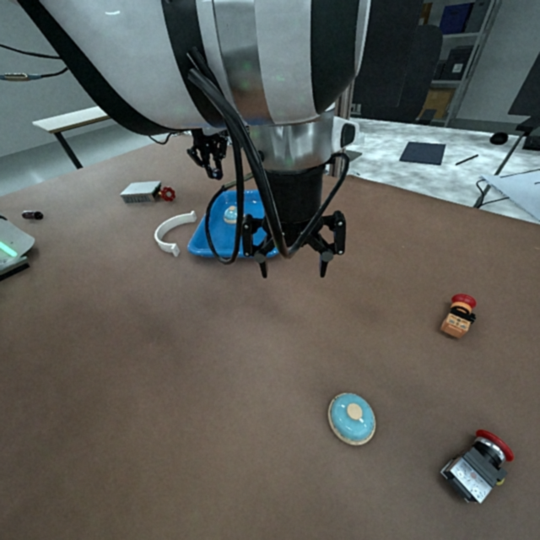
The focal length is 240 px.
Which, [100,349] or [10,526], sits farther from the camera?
[100,349]

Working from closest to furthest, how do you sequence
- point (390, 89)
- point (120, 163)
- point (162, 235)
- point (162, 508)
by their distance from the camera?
point (162, 508)
point (162, 235)
point (390, 89)
point (120, 163)

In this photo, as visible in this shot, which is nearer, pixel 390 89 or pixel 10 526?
pixel 10 526

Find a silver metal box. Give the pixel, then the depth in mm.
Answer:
[134,191], 913 mm

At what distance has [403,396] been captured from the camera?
14.74 inches

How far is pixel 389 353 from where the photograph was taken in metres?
0.42

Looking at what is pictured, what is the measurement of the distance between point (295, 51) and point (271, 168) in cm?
13.1

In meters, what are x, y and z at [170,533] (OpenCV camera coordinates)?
(-0.123, 0.327, 0.294)

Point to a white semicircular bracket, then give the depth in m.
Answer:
[175,249], 0.666 m

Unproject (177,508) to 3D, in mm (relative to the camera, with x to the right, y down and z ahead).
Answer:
(-121, 311, 309)

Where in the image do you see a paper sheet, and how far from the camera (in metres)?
(526,189), 0.734 metres

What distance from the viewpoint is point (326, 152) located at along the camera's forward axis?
24.2cm

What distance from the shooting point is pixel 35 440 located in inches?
14.99

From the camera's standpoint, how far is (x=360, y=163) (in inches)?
39.48

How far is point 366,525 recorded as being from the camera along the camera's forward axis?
0.28m

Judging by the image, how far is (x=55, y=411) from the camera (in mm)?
409

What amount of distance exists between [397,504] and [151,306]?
0.55 meters

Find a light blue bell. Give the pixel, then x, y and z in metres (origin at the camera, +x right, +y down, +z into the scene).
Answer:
(360, 418), at (0.125, 0.205, 0.327)

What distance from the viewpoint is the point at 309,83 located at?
12.5 centimetres

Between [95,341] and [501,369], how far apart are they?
75.7 cm

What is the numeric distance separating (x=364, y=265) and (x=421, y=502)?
16.41 inches
